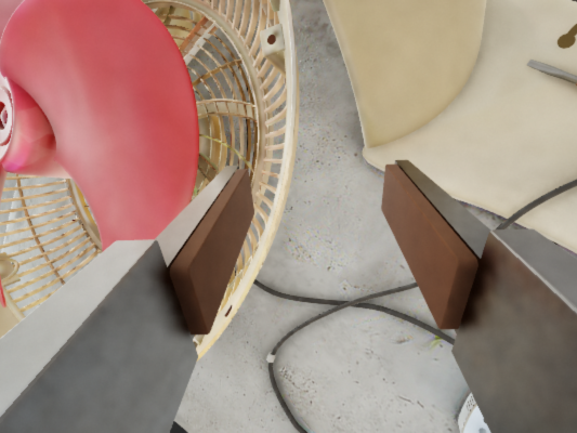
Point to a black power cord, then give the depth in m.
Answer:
(381, 309), 0.245 m

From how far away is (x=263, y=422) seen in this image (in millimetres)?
295

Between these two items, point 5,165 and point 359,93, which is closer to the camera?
point 359,93

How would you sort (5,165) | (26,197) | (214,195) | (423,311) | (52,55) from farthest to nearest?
(26,197) → (423,311) → (5,165) → (52,55) → (214,195)

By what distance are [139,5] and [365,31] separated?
10.4 centimetres

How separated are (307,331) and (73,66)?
0.863ft

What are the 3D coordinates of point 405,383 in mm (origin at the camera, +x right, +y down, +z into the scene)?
(103, 145, 237)

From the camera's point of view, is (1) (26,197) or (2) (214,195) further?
(1) (26,197)

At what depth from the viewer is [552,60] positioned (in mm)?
182

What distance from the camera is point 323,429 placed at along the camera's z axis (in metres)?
0.27

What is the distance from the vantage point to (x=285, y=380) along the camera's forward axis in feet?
0.94

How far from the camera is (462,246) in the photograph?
4.2 centimetres

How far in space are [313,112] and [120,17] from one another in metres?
0.18

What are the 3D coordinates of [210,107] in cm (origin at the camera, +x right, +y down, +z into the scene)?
(-7.0, -10.0, 26.5)

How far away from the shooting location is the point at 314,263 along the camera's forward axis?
0.28 metres

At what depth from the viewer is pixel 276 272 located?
11.59 inches

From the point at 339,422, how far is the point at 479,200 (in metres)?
0.23

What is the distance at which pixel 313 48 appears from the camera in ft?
0.93
